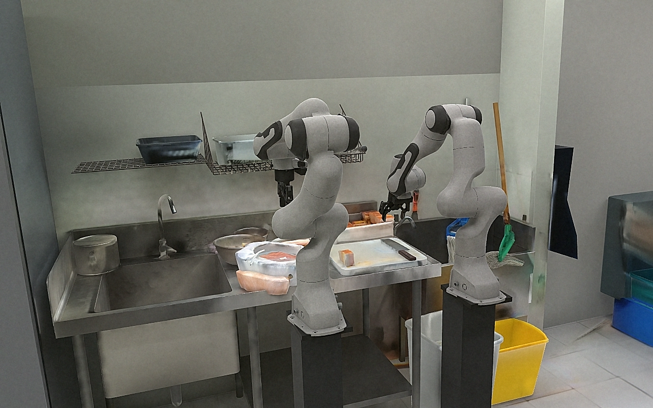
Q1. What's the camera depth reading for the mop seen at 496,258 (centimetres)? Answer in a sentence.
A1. The depth is 272 cm.

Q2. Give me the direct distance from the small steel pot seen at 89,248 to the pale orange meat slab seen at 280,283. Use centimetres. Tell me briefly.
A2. Around 88 cm.

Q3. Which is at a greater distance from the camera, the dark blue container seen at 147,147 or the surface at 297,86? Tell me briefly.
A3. Looks like the surface at 297,86.

